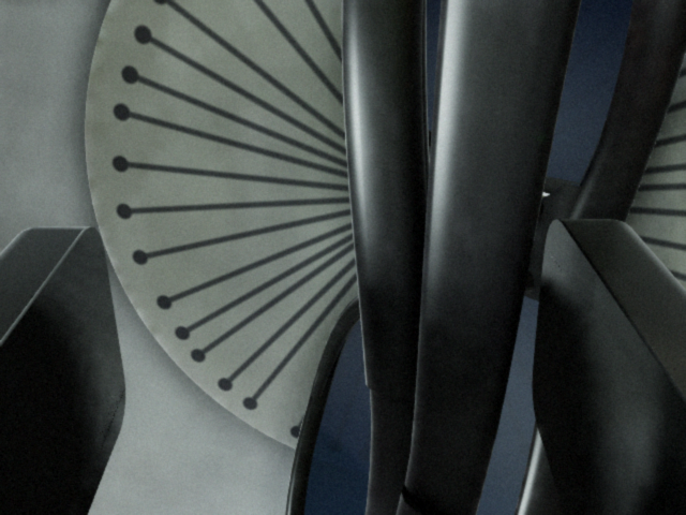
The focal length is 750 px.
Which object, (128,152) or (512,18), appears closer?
(512,18)

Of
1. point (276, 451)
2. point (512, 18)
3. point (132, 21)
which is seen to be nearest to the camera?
point (512, 18)

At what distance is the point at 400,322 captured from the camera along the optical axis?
6.2 centimetres

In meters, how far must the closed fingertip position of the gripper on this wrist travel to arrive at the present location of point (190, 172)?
0.049

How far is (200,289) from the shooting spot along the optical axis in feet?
0.399

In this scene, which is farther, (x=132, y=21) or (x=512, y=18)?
(x=132, y=21)

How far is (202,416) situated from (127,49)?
0.069 meters

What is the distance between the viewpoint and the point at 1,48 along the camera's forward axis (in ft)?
0.393

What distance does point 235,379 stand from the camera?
0.128m

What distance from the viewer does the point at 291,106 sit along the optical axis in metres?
0.107

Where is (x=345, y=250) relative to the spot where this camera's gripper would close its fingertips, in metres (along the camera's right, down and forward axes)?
(0.002, -0.006, 0.041)

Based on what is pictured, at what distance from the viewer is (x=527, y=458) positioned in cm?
11.1

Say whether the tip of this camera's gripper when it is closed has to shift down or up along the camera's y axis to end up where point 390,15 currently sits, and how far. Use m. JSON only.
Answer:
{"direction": "up", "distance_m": 0.024}

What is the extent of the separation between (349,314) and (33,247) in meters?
0.059

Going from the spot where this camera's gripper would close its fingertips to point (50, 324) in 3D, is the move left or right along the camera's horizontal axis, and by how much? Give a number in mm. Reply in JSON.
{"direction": "left", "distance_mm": 21}

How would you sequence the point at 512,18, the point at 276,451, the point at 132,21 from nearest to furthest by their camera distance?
the point at 512,18, the point at 132,21, the point at 276,451

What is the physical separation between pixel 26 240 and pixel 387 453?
0.119 ft

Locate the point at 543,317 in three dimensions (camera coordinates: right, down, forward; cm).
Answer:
(1.9, 0.6, 7.0)

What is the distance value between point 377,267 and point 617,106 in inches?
1.89

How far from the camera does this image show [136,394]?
143 mm

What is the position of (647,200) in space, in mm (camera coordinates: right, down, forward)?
(42, -8, 105)

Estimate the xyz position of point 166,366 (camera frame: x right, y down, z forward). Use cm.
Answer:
(-3.3, 2.0, 13.9)

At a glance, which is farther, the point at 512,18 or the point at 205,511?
the point at 205,511

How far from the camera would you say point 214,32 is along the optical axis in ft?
0.344

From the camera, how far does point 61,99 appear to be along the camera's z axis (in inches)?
4.79

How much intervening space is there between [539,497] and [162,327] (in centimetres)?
6.5
